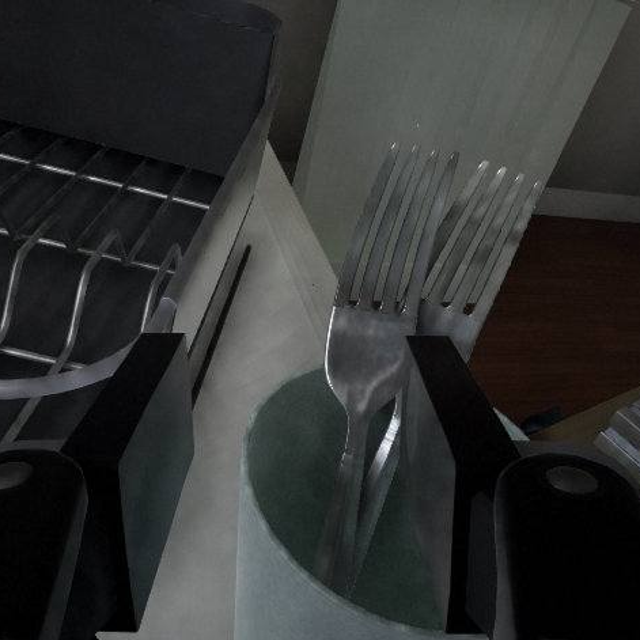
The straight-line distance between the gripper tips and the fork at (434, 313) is 10 cm.
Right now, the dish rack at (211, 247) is 17 cm from the gripper tips.
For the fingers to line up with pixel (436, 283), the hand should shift 4 cm to the right.
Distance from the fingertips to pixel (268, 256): 39 cm.
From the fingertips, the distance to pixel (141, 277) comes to 30 cm.
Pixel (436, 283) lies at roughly 19 cm from the camera.
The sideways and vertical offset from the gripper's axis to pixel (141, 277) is 10 cm to the left and 5 cm down.
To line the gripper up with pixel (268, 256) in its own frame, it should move 3 cm to the left and 6 cm down.
